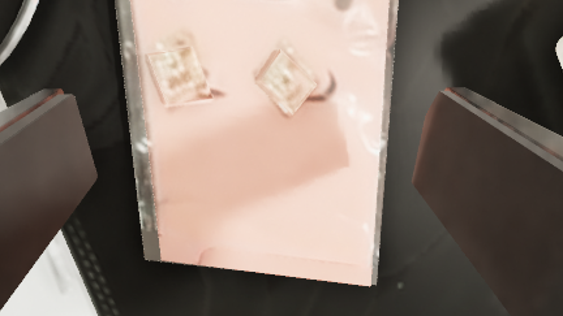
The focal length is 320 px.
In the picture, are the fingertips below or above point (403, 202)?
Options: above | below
above
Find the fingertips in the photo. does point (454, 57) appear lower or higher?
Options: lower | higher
higher
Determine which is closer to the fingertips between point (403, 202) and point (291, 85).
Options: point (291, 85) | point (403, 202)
point (291, 85)
